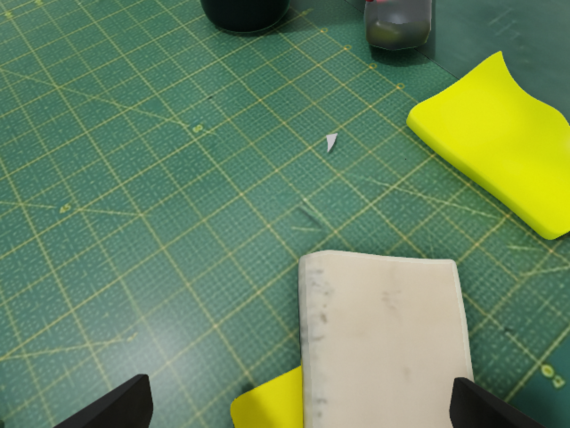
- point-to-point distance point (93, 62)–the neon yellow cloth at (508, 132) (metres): 0.281
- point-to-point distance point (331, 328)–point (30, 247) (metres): 0.164
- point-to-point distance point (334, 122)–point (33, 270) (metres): 0.187
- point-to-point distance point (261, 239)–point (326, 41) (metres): 0.161
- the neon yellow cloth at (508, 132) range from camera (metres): 0.193
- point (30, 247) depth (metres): 0.179
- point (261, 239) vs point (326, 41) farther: point (326, 41)
